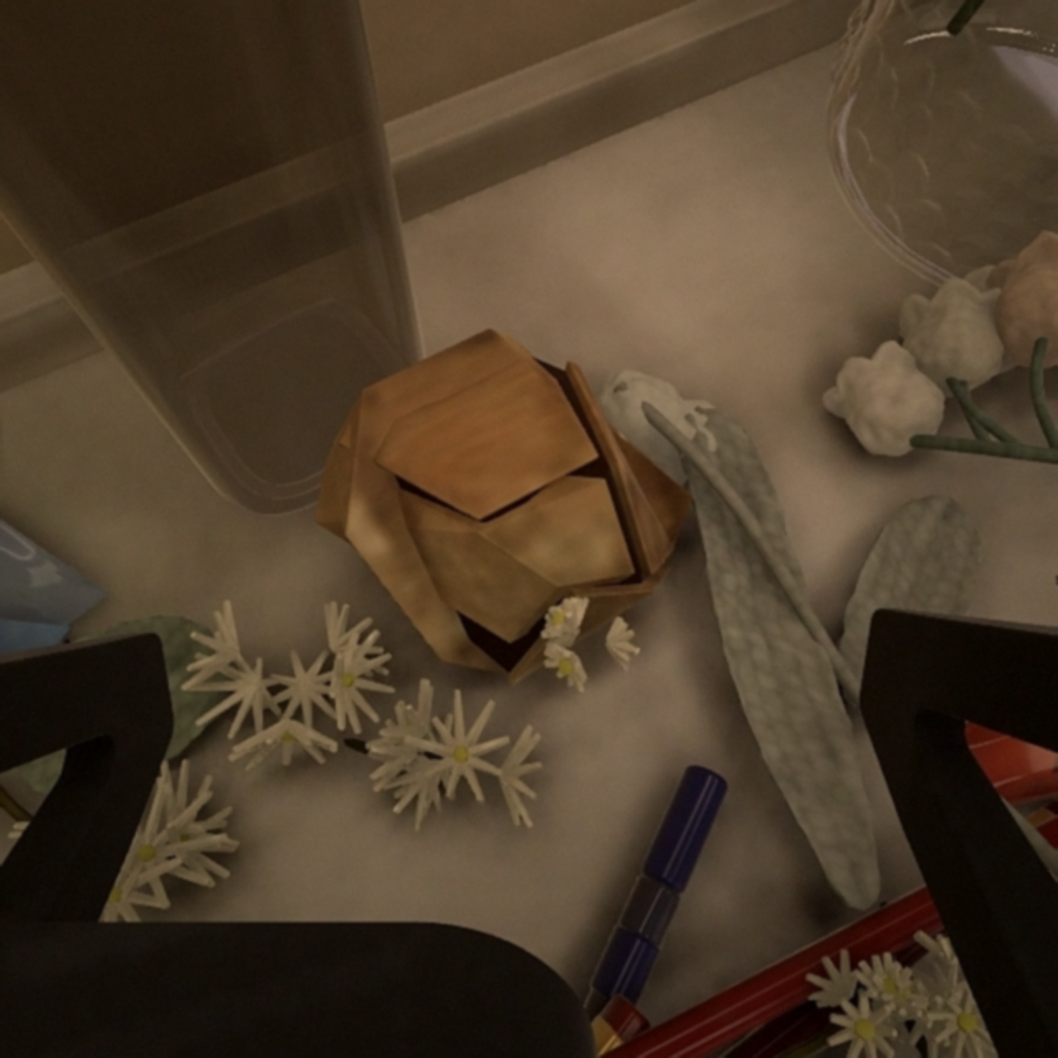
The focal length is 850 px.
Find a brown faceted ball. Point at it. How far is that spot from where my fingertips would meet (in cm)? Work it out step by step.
Where the fingertips would meet: pixel (515, 668), depth ~ 10.8 cm
Brown faceted ball: pixel (468, 533), depth ~ 14.3 cm
Forward = object depth - fingertip depth = 14.3 - 10.8 = 3.5 cm
Right of the fingertips ~ -0.9 cm
Down from the fingertips ~ -1.7 cm
Straight-line distance = sqrt(forward**2 + right**2 + down**2) = sqrt(3.5**2 + (-0.9)**2 + (-1.7)**2) = 4.0 cm
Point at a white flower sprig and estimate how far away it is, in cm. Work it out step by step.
Pixel: (228, 642)
Edge pixels: (185, 684), (391, 687)
Size in the image = sqrt((391 - 185)**2 + (687 - 684)**2) = 206 px
Actual size ~ 3.9 cm
Depth = focal length * actual size / size in the image = 850 * 3.9 / 206 = 16.1 cm
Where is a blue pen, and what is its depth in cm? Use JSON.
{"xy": [630, 961], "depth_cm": 15.4}
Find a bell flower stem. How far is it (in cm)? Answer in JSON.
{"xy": [984, 329], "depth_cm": 19.0}
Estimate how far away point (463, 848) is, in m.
0.17
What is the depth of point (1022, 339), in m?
0.19
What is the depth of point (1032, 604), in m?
0.19
